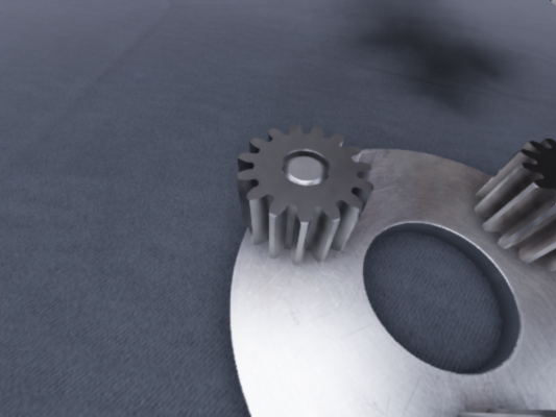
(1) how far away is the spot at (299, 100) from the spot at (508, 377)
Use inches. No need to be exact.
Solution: 6
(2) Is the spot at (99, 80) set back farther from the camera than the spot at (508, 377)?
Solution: Yes.
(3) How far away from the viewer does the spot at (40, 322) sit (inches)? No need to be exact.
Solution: 3
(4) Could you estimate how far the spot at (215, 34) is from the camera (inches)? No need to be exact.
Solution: 8
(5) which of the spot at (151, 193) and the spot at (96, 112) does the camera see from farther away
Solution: spot at (96, 112)
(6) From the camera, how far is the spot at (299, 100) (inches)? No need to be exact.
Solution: 6
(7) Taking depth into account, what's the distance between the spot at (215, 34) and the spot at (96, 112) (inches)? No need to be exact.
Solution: 5
